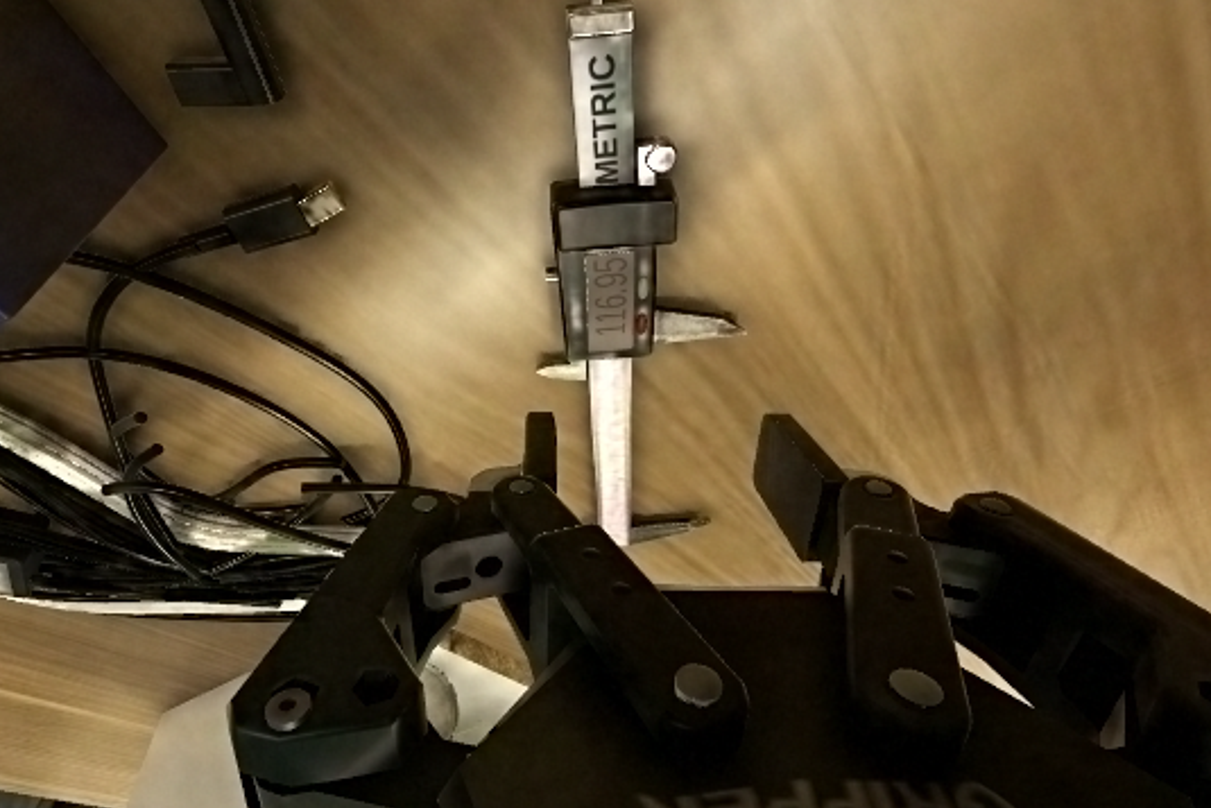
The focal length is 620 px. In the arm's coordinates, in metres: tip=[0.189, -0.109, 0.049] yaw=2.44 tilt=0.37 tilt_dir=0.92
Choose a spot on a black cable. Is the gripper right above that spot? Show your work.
Black cable: pixel (236, 71)
Where the gripper would land: (631, 322)
Error right in the image: about -0.107 m
Error up in the image: about 0.076 m
Image right, in the arm's axes = (cos(yaw), sin(yaw)) = (cos(2.44), sin(2.44)) = (-0.764, 0.645)
Image up, in the arm's axes = (-sin(yaw), cos(yaw)) = (-0.645, -0.764)
Move = error right * image right + error up * image up = -0.107 * (-0.764, 0.645) + 0.076 * (-0.645, -0.764) = (0.033, -0.127) m
New position = tip + move = (0.189, -0.109) + (0.033, -0.127) = (0.222, -0.236) m
Length of the move = sqrt(0.033^2 + (-0.127)^2) = 0.131 m
Lined up (within 0.02 m)? 0.131 >= 0.02, so no
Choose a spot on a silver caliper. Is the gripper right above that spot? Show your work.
Silver caliper: pixel (621, 202)
Where the gripper would land: (631, 322)
Error right in the image: about -0.008 m
Error up in the image: about 0.043 m
Image right, in the arm's axes = (cos(yaw), sin(yaw)) = (cos(2.44), sin(2.44)) = (-0.764, 0.645)
Image up, in the arm's axes = (-sin(yaw), cos(yaw)) = (-0.645, -0.764)
Move = error right * image right + error up * image up = -0.008 * (-0.764, 0.645) + 0.043 * (-0.645, -0.764) = (-0.022, -0.038) m
New position = tip + move = (0.189, -0.109) + (-0.022, -0.038) = (0.167, -0.147) m
Length of the move = sqrt((-0.022)^2 + (-0.038)^2) = 0.044 m
Lined up (within 0.02 m)? 0.044 >= 0.02, so no
